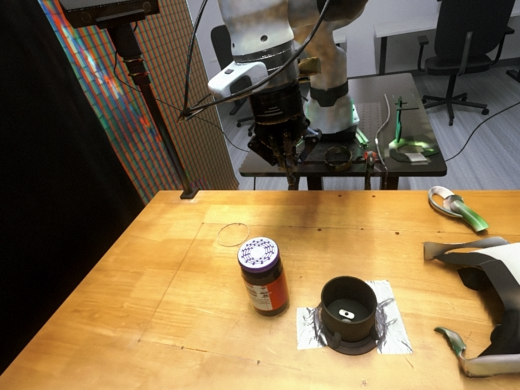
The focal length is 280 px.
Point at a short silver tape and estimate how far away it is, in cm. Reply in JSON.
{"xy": [313, 328], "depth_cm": 46.3}
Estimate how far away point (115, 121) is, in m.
1.051
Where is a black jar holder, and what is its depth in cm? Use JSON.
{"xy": [338, 338], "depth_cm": 42.5}
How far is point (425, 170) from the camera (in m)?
0.765
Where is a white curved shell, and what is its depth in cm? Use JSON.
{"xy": [506, 274], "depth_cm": 39.8}
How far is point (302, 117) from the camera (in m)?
0.432
